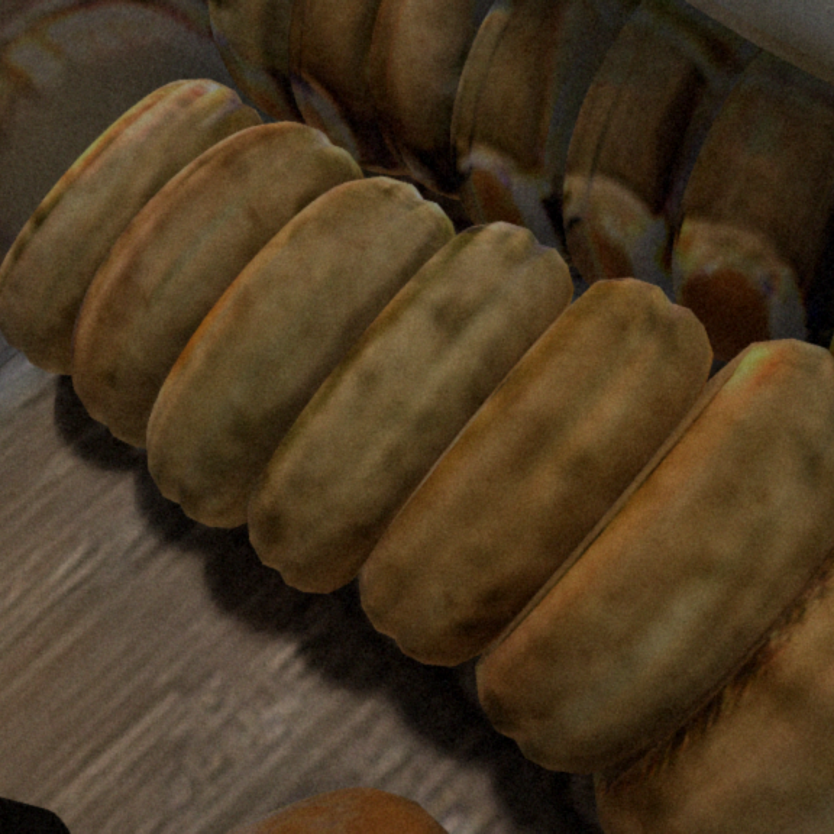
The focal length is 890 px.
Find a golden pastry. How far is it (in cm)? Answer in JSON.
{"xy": [488, 484], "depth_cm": 15.0}
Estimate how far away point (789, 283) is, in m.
0.19
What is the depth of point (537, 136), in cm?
21.9
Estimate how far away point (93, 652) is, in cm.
24.6
